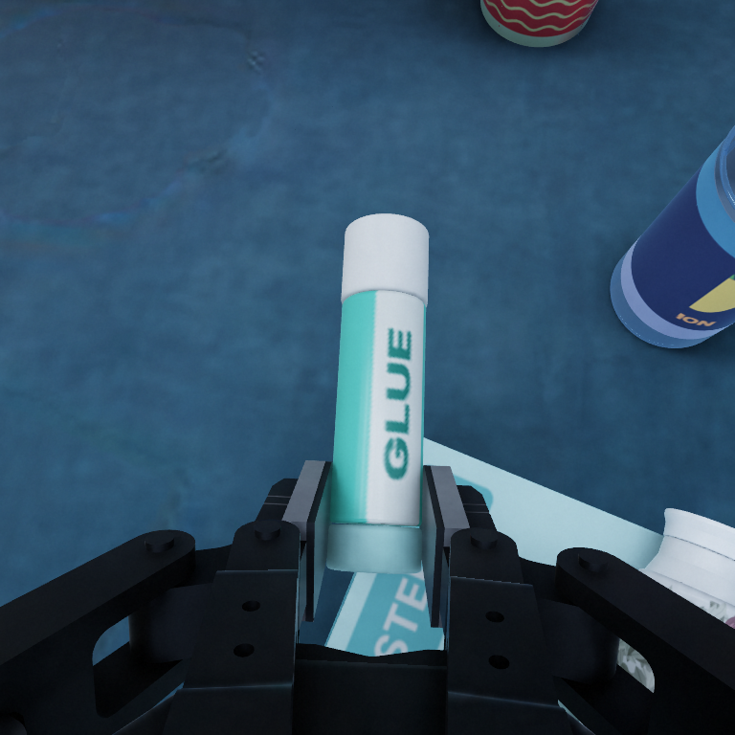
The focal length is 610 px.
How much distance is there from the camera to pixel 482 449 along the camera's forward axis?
0.326 meters

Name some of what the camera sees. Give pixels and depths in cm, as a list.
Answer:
- glue stick (391, 419): 14.8 cm

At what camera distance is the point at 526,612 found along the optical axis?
8.2 centimetres

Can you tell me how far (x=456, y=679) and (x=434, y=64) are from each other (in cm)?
39.7

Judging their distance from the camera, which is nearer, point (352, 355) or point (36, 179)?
point (352, 355)

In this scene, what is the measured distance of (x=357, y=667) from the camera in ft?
0.261

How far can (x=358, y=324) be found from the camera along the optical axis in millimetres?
156

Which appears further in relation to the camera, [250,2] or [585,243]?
[250,2]

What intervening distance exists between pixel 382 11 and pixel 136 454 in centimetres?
32.2

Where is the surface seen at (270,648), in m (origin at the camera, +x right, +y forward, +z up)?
(-0.012, 0.074, -0.034)

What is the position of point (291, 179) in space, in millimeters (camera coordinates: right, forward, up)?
(-46, 371, 115)

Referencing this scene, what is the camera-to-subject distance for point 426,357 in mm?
340

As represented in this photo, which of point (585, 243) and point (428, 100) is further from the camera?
point (428, 100)

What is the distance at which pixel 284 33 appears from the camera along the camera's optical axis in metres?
0.399

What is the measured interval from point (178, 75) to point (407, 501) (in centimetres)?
35.7

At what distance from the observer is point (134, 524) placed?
0.319 metres

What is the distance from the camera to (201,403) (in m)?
0.335

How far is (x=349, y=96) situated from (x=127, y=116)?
0.141 m
